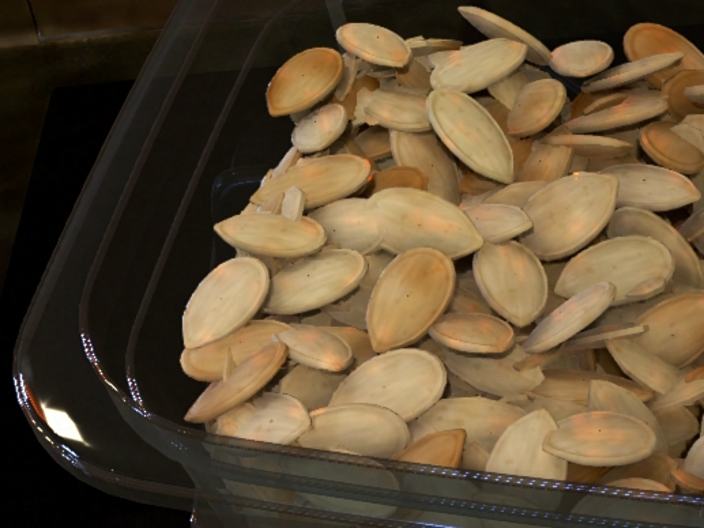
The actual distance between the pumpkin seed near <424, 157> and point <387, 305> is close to 4.3 cm.
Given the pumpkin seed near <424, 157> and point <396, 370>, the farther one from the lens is the pumpkin seed near <424, 157>.
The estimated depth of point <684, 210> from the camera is 27.9 cm.
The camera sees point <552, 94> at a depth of 27.0 cm.
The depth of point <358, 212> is 25.3 cm.
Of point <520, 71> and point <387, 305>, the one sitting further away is point <520, 71>.
